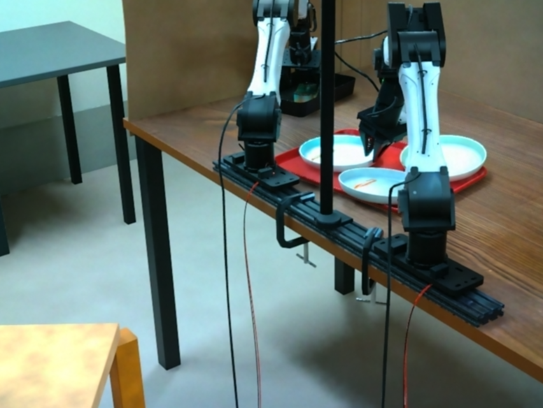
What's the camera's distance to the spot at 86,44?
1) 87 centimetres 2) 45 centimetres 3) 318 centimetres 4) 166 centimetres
3) 318 centimetres
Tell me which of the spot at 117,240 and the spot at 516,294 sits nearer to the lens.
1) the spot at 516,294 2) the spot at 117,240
1) the spot at 516,294
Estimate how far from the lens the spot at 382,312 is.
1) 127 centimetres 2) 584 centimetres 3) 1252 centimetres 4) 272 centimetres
4) 272 centimetres
